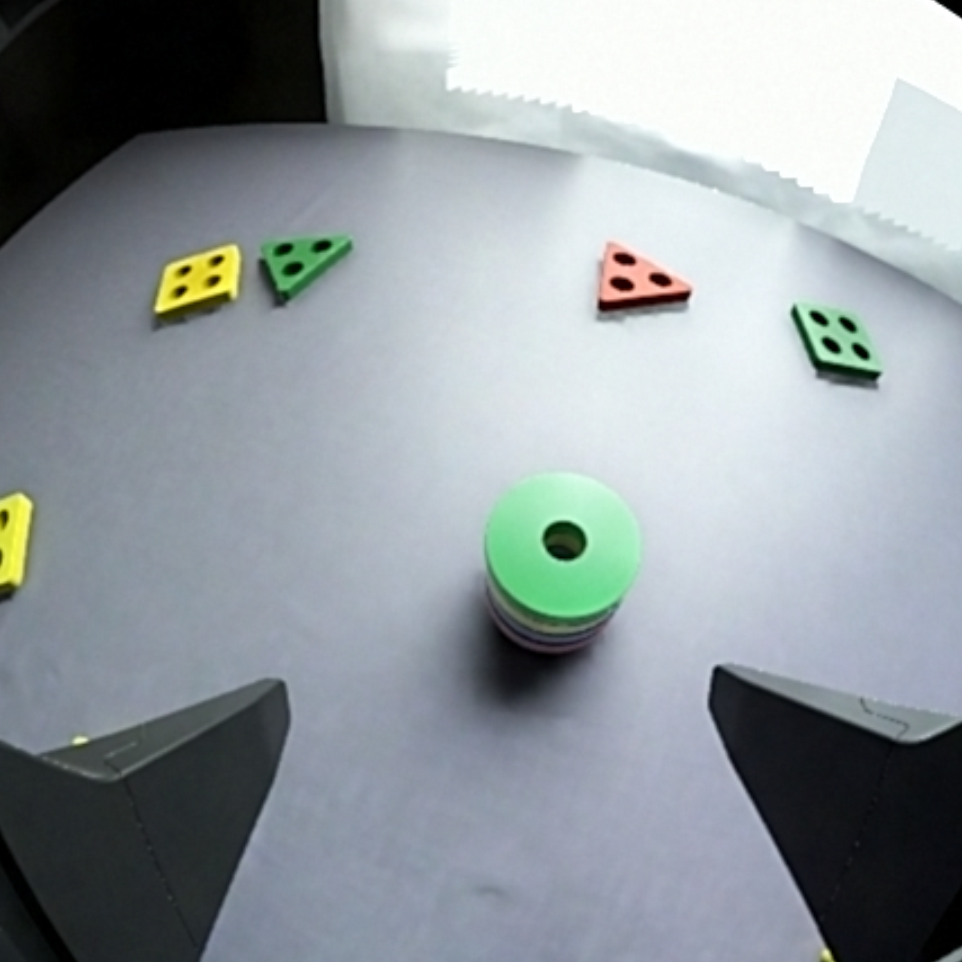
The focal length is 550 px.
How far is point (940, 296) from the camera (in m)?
0.263
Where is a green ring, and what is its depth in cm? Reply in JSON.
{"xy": [548, 580], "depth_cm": 14.5}
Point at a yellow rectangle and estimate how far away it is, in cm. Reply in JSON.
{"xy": [10, 544], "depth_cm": 18.3}
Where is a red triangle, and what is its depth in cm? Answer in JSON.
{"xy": [640, 282], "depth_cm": 23.9}
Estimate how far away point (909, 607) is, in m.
0.168
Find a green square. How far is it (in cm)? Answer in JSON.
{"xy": [845, 357], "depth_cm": 21.8}
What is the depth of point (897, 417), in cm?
21.1
